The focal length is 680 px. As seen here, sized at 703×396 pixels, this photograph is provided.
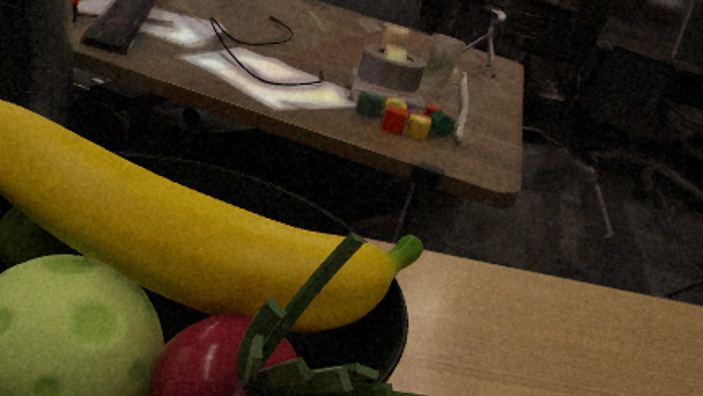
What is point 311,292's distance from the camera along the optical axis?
6.97 inches

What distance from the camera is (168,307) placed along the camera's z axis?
249mm

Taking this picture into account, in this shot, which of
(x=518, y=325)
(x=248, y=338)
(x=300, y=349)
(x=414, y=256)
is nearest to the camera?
(x=248, y=338)

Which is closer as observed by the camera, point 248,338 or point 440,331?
point 248,338

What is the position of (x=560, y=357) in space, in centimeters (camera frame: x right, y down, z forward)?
(11.4, 8.7, 36.7)

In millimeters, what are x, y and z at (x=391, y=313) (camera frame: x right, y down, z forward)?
(15, 43, 253)

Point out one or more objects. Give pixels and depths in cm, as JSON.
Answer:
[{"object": "red radish", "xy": [238, 375], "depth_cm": 19.8}, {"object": "yellow banana", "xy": [178, 258], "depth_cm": 21.4}]

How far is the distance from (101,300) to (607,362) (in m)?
0.283

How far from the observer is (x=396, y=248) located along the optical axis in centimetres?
26.5

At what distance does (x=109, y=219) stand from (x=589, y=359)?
275 mm

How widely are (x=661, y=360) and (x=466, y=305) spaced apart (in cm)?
11.9

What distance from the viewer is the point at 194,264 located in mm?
215

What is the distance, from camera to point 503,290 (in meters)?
0.418

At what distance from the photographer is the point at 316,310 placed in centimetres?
23.0

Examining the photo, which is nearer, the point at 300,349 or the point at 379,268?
the point at 379,268

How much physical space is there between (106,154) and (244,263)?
60 mm

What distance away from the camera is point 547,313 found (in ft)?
1.334

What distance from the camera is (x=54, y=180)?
0.715ft
